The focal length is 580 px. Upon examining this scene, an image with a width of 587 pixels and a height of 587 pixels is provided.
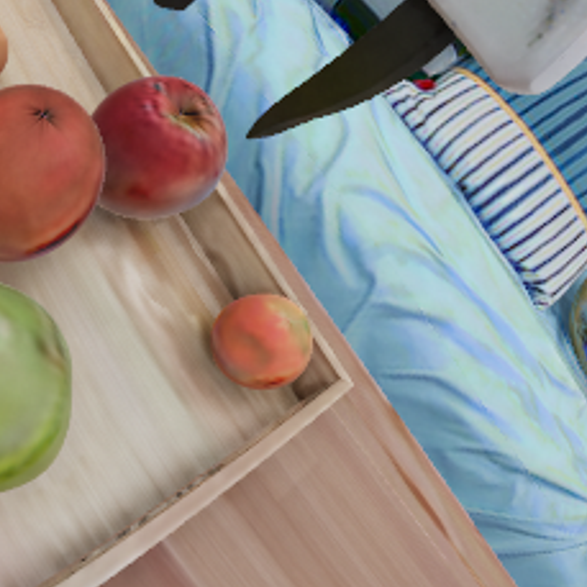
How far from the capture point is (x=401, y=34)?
192mm

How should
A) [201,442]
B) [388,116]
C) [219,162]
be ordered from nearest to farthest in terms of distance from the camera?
[201,442] → [219,162] → [388,116]

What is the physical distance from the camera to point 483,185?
859 millimetres

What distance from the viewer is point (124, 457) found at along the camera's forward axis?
23.6 centimetres

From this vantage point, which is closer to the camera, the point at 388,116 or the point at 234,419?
the point at 234,419

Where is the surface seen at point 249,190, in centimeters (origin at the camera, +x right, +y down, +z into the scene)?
(-5.0, -11.7, 65.7)

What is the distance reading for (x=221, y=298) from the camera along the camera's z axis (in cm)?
33.7

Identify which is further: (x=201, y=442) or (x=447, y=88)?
(x=447, y=88)

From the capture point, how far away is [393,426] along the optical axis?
1.297 feet

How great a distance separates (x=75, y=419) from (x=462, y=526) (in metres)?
0.292

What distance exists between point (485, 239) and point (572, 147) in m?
0.221

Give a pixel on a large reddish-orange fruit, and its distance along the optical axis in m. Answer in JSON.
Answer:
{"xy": [49, 155], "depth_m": 0.200}

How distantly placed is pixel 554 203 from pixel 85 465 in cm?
82.4

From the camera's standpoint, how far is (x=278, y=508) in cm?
28.4

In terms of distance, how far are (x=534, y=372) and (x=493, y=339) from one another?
0.344 ft

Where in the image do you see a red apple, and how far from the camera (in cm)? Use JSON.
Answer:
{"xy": [155, 180], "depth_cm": 27.2}

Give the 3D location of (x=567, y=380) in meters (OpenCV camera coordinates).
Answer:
(0.419, 0.135, 0.816)

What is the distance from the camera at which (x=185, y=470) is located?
25.5cm

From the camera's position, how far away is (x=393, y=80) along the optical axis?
0.687 ft
